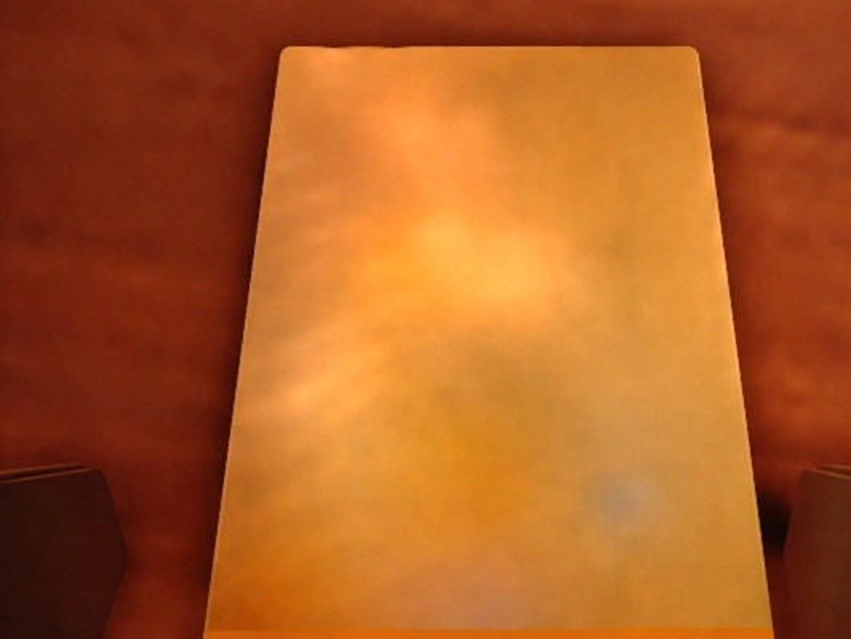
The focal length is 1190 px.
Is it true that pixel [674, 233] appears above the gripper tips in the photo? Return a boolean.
True.
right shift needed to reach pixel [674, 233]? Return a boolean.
true
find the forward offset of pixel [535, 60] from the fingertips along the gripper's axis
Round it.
Around 1 in forward.
